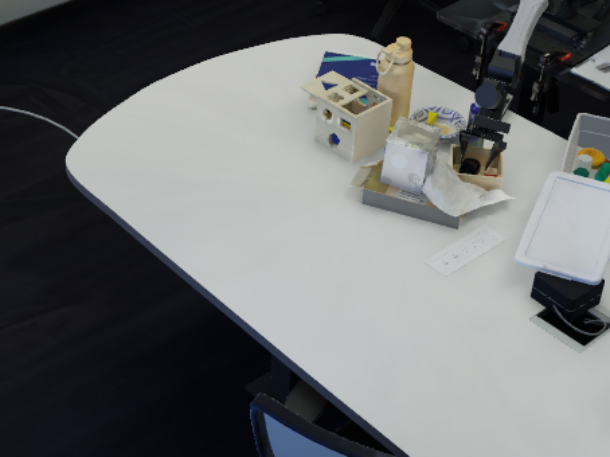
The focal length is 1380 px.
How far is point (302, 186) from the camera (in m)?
3.458
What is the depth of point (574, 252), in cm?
316.8
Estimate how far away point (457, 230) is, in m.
3.349
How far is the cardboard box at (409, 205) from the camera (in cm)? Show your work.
True size ≈ 25.9 cm
Edges: (357, 173), (442, 225)
Apparent size = √((442 - 357)² + (225 - 173)²) = 100 px
Distance from the camera = focal length · true size / apparent size = 1380 · 25.9 / 100 = 357.4 cm
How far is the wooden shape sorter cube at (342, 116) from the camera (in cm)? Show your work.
True size ≈ 19.4 cm
Edges: (325, 146), (362, 82)
Apparent size = √((362 - 325)² + (146 - 82)²) = 74 px
Distance from the camera = focal length · true size / apparent size = 1380 · 19.4 / 74 = 361.8 cm
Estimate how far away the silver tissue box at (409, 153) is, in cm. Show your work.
True size ≈ 17.0 cm
Edges: (400, 187), (419, 120)
Apparent size = √((419 - 400)² + (187 - 120)²) = 70 px
Distance from the camera = focal length · true size / apparent size = 1380 · 17.0 / 70 = 335.1 cm
